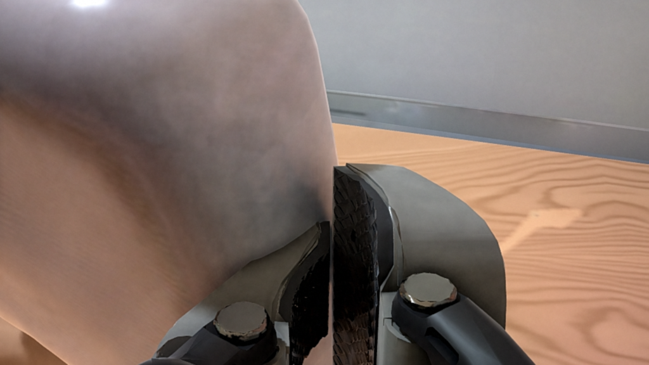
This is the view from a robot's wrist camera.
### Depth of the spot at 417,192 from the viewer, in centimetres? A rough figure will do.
About 10 centimetres.

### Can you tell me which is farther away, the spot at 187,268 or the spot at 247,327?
The spot at 187,268.

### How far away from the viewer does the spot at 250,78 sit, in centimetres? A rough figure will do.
About 10 centimetres.

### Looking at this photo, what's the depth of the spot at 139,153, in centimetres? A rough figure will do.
About 10 centimetres.

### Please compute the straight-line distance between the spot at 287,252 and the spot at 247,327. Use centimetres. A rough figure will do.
About 3 centimetres.

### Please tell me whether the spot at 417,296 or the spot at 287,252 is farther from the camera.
The spot at 287,252.

